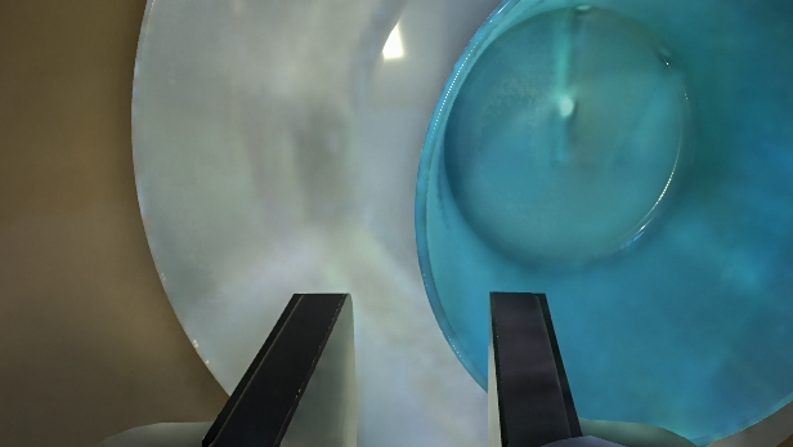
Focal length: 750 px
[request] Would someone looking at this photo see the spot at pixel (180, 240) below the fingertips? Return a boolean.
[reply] False.
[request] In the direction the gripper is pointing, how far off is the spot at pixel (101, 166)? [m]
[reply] About 0.084m.
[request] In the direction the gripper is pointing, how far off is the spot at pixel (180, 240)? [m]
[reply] About 0.066m.
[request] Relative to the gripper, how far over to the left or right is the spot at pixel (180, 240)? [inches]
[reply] 2.3in left to line up with the spot at pixel (180, 240).
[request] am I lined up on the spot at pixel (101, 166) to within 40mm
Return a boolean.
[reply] False
